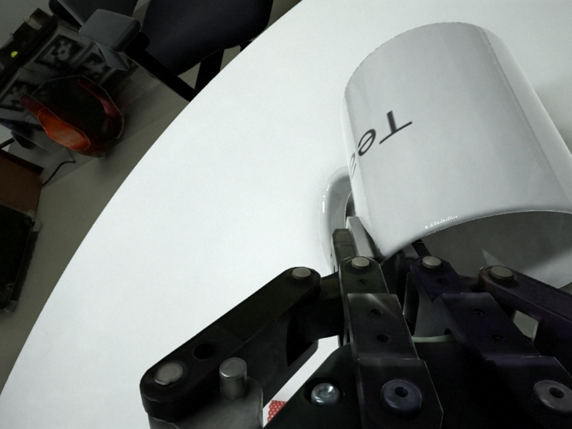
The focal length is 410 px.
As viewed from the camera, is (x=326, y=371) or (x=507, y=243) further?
(x=507, y=243)

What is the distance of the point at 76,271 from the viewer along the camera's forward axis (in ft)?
1.211

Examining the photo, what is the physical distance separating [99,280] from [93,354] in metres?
0.062

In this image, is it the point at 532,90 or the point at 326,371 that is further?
the point at 532,90

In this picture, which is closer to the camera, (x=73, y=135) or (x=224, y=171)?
(x=224, y=171)

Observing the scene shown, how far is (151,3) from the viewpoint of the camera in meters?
1.194

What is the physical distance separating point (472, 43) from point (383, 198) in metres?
0.073

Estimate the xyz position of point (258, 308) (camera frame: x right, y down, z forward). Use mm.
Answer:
(-7, 24, 106)

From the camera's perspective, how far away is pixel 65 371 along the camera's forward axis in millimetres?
318

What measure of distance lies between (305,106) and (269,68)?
6.9 centimetres

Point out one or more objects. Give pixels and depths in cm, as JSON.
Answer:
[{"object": "white mug", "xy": [424, 158], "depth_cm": 13.5}]

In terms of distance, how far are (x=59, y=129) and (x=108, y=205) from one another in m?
1.483

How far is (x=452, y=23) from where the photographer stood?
167mm

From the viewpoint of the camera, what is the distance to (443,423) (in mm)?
75

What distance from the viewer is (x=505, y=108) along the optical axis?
13.8cm

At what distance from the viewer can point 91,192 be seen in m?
1.929

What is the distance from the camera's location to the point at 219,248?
28.9 centimetres

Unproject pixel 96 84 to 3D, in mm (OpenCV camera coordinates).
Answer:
(-819, -560, 1790)
